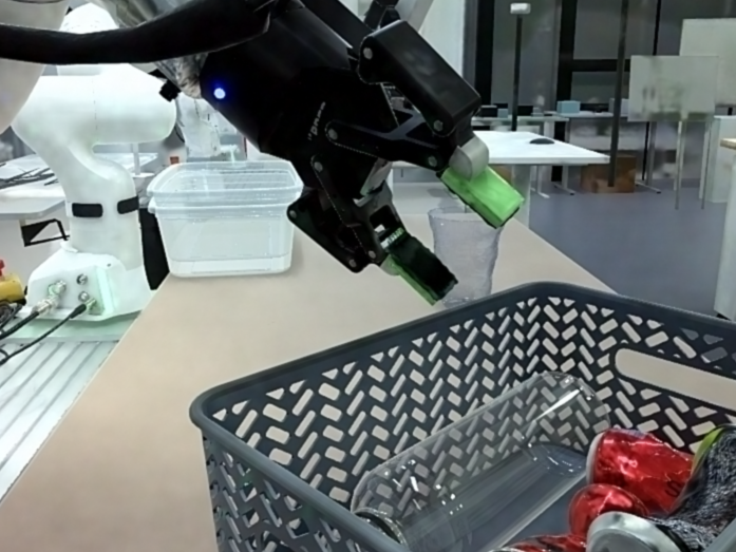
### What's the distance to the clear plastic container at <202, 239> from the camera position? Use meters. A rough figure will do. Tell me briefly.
About 1.00 m from the camera.

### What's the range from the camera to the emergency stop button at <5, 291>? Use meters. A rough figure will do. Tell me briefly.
Close to 1.24 m.

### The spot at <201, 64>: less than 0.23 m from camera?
no

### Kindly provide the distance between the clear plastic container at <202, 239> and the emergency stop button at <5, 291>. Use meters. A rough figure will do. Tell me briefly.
It comes to 0.46 m.

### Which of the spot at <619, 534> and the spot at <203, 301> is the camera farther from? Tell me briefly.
The spot at <203, 301>, I'd say.

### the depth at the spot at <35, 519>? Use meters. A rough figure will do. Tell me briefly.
The camera is 0.48 m from the spot at <35, 519>.

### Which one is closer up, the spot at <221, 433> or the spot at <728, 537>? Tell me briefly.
Should be the spot at <728, 537>.

